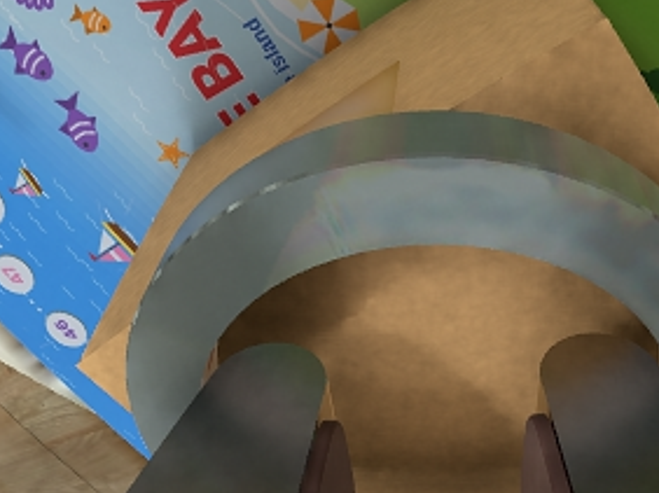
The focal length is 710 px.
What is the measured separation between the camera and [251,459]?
10.4 cm

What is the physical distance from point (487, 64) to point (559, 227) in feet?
0.14

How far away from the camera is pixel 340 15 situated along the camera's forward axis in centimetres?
21.0

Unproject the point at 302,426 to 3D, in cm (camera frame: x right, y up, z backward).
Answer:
(-0.4, -2.8, -10.8)

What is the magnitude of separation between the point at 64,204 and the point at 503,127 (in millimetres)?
208

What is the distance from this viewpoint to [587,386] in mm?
107

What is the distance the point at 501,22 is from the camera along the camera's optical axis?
0.14 meters

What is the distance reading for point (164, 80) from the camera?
22.9 cm

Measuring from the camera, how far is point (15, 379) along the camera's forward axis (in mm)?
773

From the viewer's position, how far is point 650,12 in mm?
194

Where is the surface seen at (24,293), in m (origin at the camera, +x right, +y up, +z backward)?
(-0.134, -0.017, -0.291)

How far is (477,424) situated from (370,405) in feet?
0.08

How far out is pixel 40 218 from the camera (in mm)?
267

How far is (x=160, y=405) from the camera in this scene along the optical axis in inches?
4.91

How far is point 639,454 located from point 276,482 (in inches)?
2.13

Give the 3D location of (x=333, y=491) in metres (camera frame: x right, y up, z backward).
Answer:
(0.000, -0.039, -0.109)
